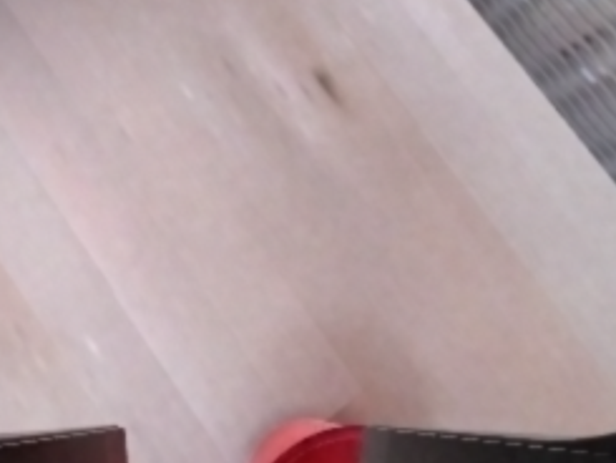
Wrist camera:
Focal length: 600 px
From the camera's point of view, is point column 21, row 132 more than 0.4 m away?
no

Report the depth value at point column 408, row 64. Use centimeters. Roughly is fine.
30 cm

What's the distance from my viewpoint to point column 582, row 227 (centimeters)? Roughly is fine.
31 cm

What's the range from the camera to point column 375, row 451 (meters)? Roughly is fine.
0.10 m

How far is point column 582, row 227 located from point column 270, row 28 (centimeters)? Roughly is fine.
18 cm

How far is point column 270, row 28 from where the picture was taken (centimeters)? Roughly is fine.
29 cm

